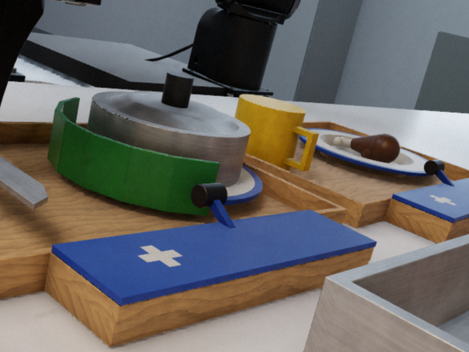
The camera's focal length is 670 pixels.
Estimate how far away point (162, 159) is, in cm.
33.0
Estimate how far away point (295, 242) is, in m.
0.30
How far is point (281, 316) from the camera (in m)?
0.27
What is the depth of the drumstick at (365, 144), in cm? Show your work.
Actual span: about 6.0 cm
Endpoints: (335, 138), (400, 151)
Span in pixels = sqrt((400 - 335)^2 + (151 - 138)^2) = 66 px
Depth = focal length * actual span / span in pixels = 670 * 6.0 / 66 = 60.9 cm
